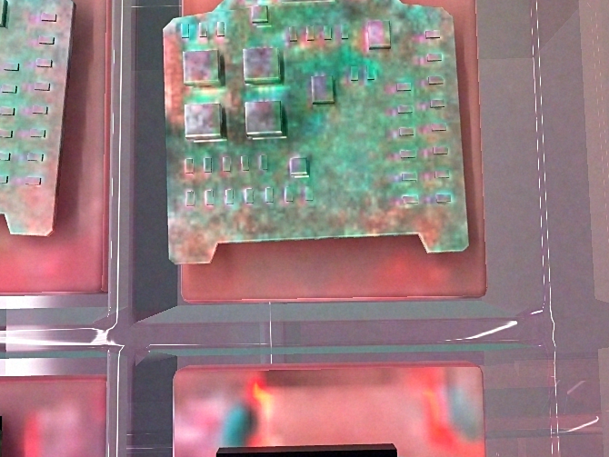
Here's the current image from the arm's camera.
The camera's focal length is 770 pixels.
Between the green circuit board at (295, 84) and the spot at pixel (364, 395), what's the distance? Answer in cm.
Roughly 5.9 centimeters
Quick one: depth of the green circuit board at (295, 84)? Answer in cm.
Roughly 14.2 centimeters
Estimate depth: the spot at pixel (204, 385). Answer in cm.
Roughly 14.4 centimeters
Estimate depth: the spot at pixel (253, 4). Answer in cm.
Roughly 14.4 centimeters
